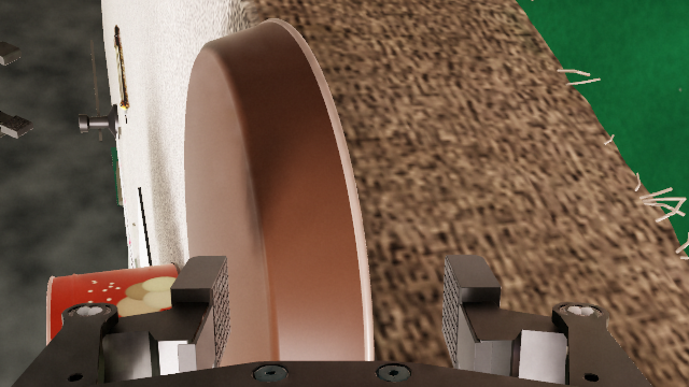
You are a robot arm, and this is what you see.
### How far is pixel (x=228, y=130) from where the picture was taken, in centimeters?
17.7cm

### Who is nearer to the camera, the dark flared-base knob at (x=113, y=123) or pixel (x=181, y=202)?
Pixel (x=181, y=202)

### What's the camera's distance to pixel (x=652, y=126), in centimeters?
44.6cm

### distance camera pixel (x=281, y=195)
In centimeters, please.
15.4cm

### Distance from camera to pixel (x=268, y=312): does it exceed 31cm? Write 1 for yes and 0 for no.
0

